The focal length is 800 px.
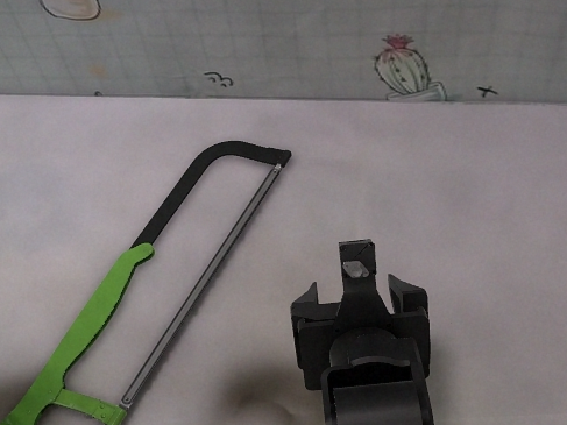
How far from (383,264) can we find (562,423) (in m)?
0.224

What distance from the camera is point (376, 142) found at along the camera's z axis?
90.0 cm

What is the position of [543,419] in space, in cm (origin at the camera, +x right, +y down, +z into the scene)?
(23.2, 18.5, 71.4)

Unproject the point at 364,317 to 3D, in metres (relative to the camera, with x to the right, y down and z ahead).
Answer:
(0.063, 0.081, 0.618)

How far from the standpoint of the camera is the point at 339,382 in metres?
0.588

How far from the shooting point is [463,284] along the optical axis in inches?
31.26

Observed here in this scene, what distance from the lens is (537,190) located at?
84.7 cm

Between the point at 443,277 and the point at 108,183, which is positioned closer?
the point at 443,277

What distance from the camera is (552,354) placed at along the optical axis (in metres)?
0.747

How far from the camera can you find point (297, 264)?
82.2 cm

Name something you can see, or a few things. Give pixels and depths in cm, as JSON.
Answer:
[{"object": "dark grey saw blade", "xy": [208, 275], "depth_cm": 81.2}]

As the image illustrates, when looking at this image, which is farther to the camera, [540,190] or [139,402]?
[540,190]

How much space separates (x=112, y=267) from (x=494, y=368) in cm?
39.5

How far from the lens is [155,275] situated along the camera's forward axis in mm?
830

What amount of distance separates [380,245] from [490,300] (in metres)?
0.124

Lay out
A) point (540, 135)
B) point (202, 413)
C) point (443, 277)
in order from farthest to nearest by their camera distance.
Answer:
1. point (540, 135)
2. point (443, 277)
3. point (202, 413)

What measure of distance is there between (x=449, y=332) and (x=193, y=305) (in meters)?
0.252

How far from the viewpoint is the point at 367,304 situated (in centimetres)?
61.2
